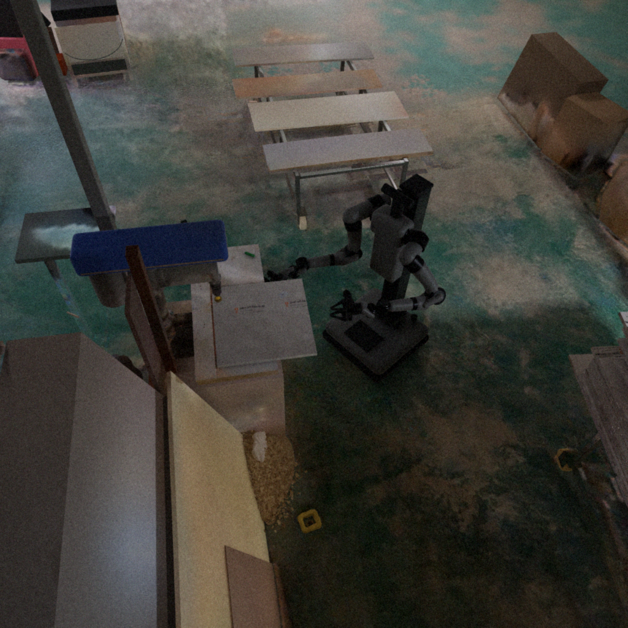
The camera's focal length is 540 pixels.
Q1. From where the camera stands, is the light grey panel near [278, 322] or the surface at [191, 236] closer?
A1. the surface at [191, 236]

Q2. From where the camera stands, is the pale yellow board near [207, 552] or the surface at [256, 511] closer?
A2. the pale yellow board near [207, 552]

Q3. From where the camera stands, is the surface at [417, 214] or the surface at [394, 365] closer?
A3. the surface at [417, 214]

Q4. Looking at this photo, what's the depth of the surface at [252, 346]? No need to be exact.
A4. ~2.4 m

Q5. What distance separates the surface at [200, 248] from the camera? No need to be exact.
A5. ~2.2 m

